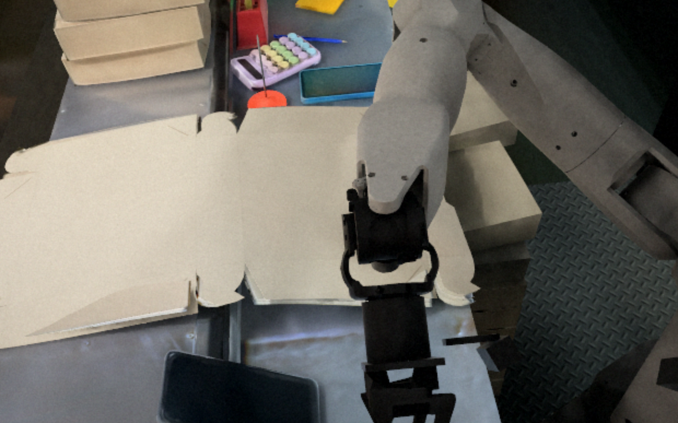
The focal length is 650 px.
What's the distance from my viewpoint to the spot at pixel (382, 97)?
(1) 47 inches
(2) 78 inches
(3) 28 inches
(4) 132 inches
3
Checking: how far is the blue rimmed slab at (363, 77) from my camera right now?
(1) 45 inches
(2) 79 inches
1
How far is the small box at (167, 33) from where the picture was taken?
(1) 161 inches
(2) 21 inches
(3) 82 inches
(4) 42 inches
4
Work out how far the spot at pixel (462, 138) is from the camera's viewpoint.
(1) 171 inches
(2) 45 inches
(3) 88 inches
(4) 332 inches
2
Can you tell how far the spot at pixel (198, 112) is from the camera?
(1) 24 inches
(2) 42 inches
2
